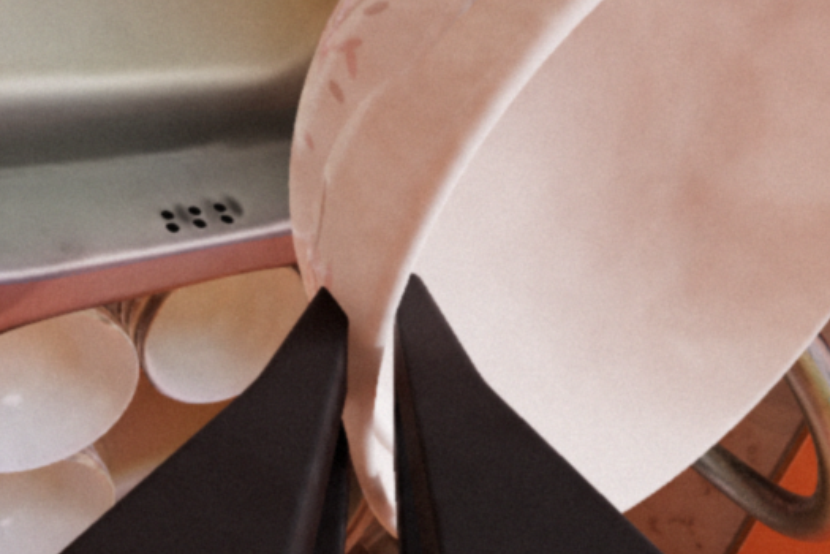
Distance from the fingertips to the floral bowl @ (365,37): 0.036 m.
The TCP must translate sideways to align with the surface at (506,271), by 0.025 m right.
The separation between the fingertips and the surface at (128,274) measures 0.341 m.
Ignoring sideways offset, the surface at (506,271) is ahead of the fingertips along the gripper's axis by 0.046 m.
